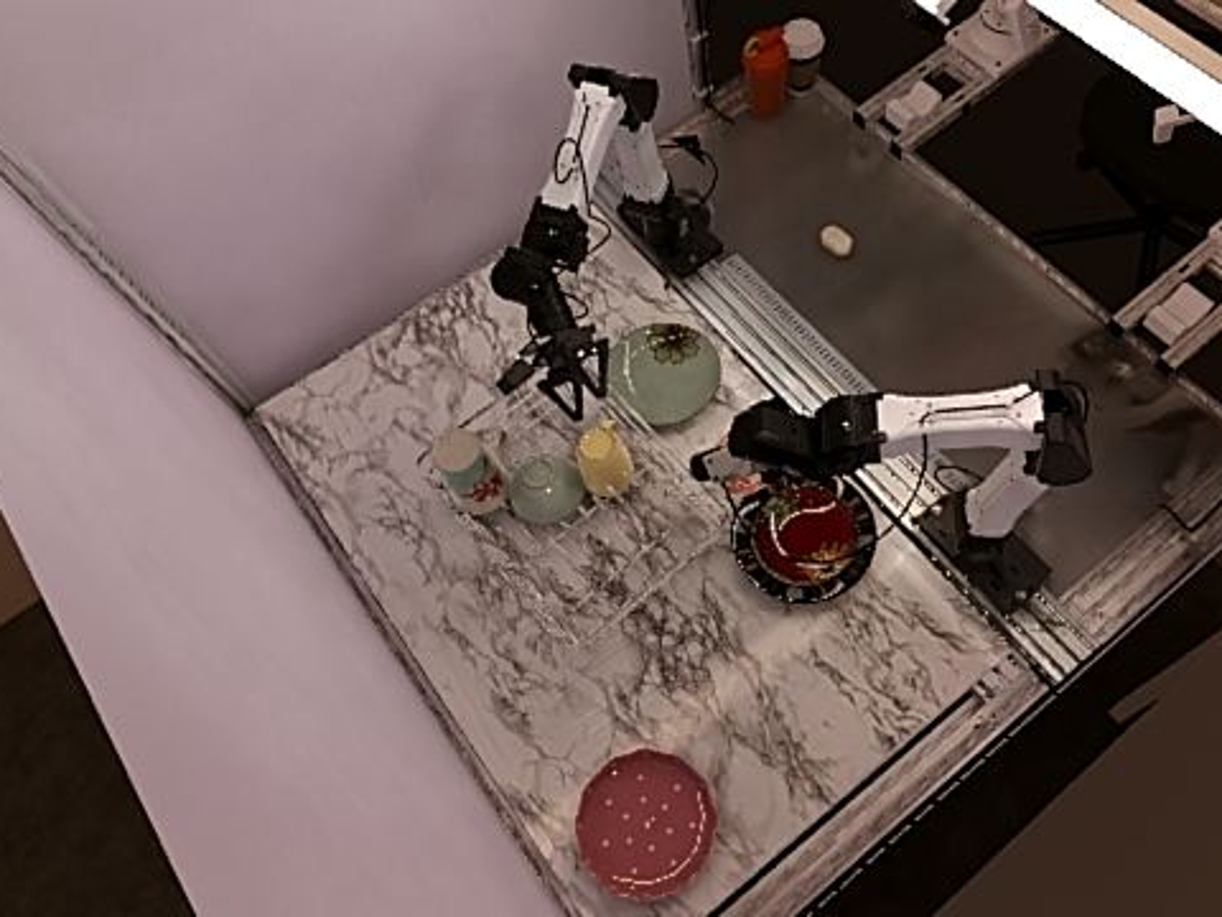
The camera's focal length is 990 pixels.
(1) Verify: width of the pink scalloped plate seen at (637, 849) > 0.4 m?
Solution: no
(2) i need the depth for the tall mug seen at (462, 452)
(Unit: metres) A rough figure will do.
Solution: 1.5
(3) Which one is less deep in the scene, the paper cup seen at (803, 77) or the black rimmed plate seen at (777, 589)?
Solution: black rimmed plate
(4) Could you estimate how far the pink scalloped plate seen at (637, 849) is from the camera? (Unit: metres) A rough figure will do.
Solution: 1.4
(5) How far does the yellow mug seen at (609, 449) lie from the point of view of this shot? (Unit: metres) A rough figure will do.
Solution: 1.5
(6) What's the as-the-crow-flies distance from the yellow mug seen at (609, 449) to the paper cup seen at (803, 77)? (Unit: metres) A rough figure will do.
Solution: 0.9
